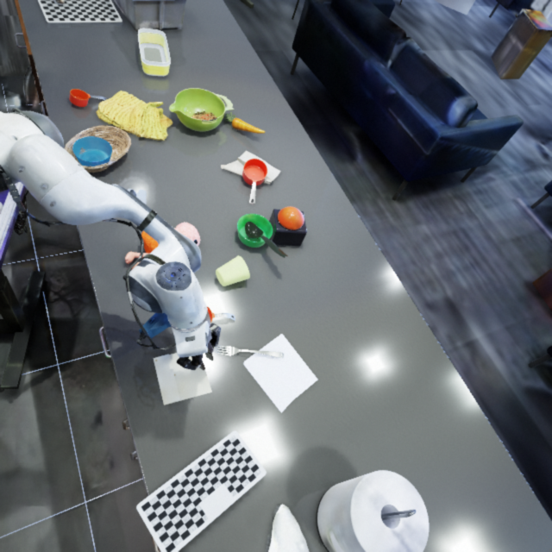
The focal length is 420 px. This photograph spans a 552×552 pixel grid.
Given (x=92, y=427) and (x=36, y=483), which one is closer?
(x=36, y=483)

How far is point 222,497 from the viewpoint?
3.135 ft

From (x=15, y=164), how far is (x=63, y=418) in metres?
1.373

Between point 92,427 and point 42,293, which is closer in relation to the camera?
point 92,427

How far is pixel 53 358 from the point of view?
75.64 inches

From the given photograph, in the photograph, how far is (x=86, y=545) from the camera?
159.1 centimetres

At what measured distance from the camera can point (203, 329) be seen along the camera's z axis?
90.5 cm

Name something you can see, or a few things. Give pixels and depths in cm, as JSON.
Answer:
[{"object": "checkerboard sheet", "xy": [185, 493], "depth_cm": 94.7}, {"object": "yellow rectangular container", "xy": [154, 63], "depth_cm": 167.7}, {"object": "large green bowl", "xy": [200, 103], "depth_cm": 166.1}]

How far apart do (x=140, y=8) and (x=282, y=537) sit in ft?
6.610

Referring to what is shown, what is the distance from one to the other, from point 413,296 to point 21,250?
225.4 centimetres

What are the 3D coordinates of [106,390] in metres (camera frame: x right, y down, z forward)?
(-0.770, 0.519, 1.904)

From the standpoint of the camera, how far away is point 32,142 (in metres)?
0.783

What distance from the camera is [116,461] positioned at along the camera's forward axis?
1.764 metres

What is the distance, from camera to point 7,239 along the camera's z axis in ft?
4.123

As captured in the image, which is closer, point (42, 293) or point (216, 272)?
point (216, 272)

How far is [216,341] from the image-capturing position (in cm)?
106.2

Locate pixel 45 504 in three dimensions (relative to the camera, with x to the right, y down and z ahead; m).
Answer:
(-0.895, 0.885, 1.627)

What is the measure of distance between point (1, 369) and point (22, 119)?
55.27 inches
